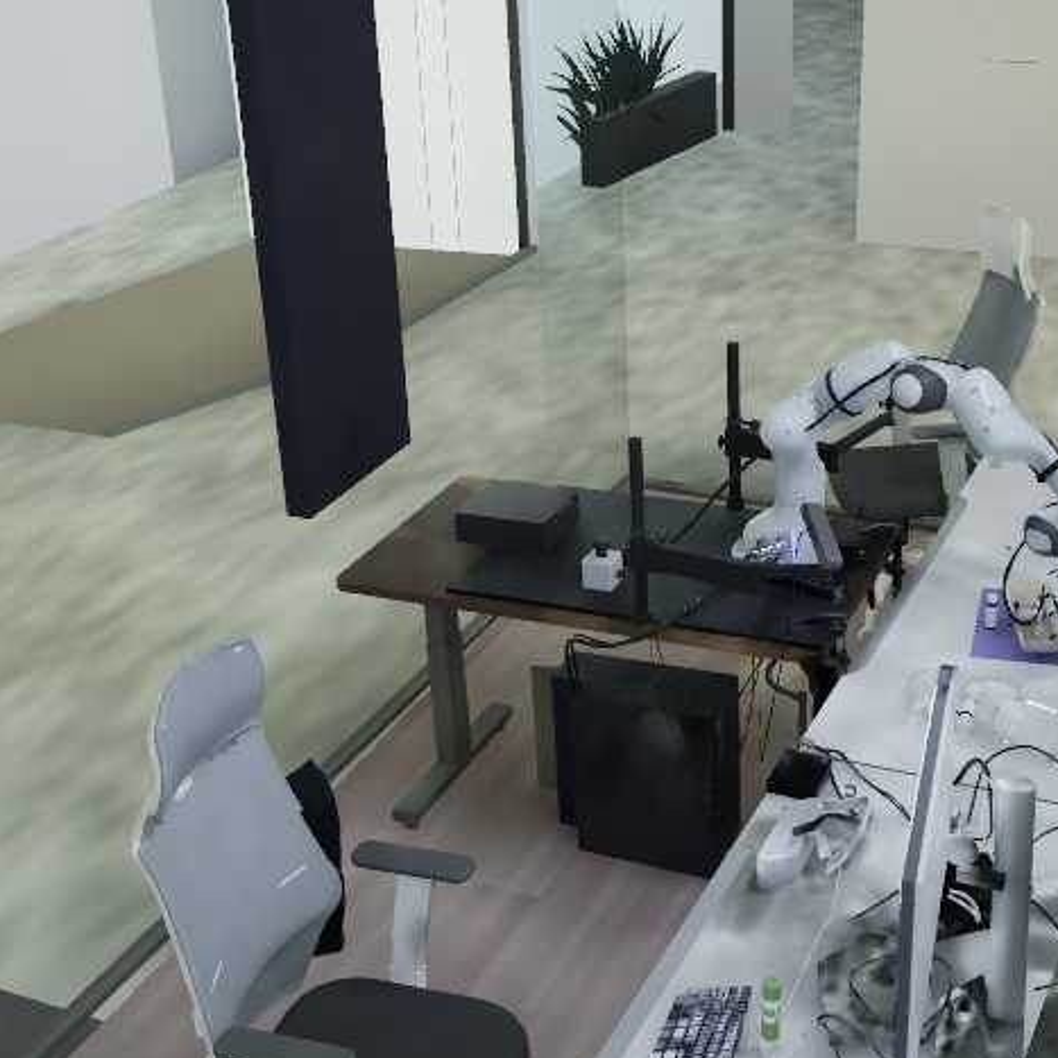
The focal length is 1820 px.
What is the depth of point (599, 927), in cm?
421.9
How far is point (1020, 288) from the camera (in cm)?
527.7
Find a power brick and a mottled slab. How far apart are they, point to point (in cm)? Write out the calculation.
Power brick: pixel (809, 773), depth: about 339.7 cm
Mottled slab: pixel (866, 943), depth: about 297.1 cm
Difference across the image: about 22.5 cm
Depth difference = 339.7 - 297.1 = 42.6 cm
Total distance = sqrt(difference across the image^2 + depth difference^2) = sqrt(22.5^2 + 42.6^2) = 48.2 cm
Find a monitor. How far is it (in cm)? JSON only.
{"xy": [968, 1029], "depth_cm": 277.0}
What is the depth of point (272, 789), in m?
3.281
